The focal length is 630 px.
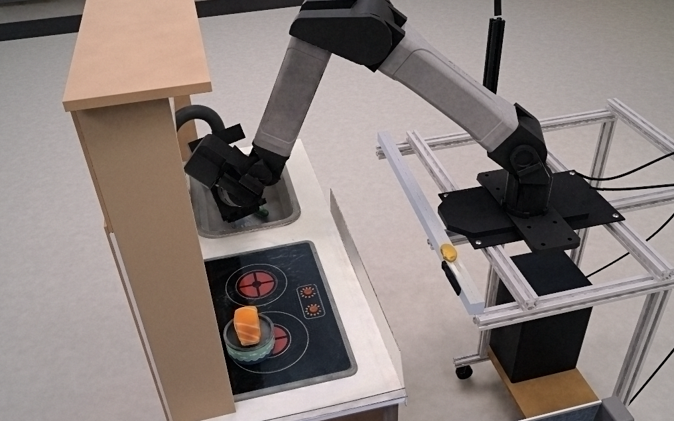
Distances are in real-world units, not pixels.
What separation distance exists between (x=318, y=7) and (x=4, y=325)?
1514mm

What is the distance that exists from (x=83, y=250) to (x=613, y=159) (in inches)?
77.53

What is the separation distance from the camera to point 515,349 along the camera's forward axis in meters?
1.44

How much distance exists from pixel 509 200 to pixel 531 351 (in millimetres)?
651

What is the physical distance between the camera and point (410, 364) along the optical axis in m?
1.66

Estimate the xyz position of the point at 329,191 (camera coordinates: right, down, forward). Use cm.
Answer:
(-2.8, -7.1, 233.0)

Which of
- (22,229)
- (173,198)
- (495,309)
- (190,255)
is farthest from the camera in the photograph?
(22,229)

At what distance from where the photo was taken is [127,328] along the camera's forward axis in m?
1.81

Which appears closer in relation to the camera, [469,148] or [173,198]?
[173,198]

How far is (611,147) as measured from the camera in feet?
8.21

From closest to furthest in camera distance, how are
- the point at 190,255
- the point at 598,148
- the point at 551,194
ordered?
1. the point at 190,255
2. the point at 551,194
3. the point at 598,148

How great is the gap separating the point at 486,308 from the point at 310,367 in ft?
0.79

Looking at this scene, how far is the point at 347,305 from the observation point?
2.944 ft

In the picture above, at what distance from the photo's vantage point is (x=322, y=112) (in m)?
2.84

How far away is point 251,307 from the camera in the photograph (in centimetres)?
81.5

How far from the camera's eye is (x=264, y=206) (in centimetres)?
121.6

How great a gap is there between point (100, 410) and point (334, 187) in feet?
3.69

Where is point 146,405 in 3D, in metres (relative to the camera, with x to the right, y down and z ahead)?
(-0.480, 0.493, 1.592)

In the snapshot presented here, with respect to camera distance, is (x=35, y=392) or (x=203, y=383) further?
(x=35, y=392)

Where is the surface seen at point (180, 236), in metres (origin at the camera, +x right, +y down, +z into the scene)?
(-0.147, 0.024, 0.592)

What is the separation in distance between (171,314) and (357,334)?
0.29 metres

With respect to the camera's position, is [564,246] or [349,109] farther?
[349,109]

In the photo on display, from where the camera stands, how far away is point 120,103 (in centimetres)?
49.1
